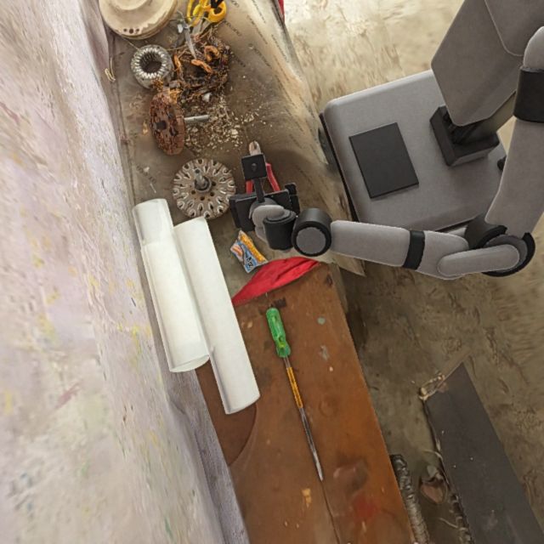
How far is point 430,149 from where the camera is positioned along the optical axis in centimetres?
133.4

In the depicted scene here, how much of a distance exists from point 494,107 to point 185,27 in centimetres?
71.0

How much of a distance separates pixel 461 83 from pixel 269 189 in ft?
1.455

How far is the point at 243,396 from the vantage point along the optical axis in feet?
2.973

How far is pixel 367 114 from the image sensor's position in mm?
1352

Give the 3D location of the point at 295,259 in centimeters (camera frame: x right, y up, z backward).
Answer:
(5.2, 2.8, -101.8)

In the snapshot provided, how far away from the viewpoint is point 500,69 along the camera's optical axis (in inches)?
30.36

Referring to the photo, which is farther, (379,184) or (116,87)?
(379,184)

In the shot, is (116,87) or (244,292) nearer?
(244,292)

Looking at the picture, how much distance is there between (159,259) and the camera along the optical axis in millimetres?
932

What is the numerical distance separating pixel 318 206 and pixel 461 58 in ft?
1.319

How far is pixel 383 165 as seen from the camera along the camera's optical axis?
132.4cm

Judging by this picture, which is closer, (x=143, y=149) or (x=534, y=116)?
(x=534, y=116)

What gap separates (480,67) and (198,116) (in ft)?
1.918

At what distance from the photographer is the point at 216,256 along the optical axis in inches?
38.45

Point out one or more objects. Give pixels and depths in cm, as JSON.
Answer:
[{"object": "brown slotted motor disc", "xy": [198, 175], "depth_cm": 90.1}, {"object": "reddish-brown motor core", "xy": [167, 122], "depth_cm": 98.3}, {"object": "white tube", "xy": [193, 236], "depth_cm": 95.0}, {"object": "open yellow handled scissors", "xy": [181, 36], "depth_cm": 107.3}, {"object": "slotted stator ring", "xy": [166, 66], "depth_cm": 104.8}, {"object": "red cloth", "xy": [261, 280], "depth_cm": 101.3}]

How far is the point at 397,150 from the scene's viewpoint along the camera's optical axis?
1328mm

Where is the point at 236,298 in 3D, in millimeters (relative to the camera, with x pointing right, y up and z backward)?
(-78, -59, -1008)
